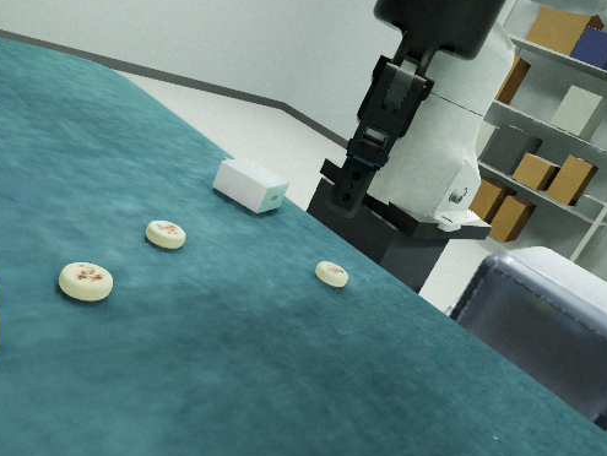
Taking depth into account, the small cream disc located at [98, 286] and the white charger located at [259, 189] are 0.224 metres apart.
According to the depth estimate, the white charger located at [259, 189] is 0.482 metres from the camera.
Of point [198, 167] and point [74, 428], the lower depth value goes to point [74, 428].
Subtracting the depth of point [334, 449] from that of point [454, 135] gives 0.385 metres.
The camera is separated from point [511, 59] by 0.627 metres.
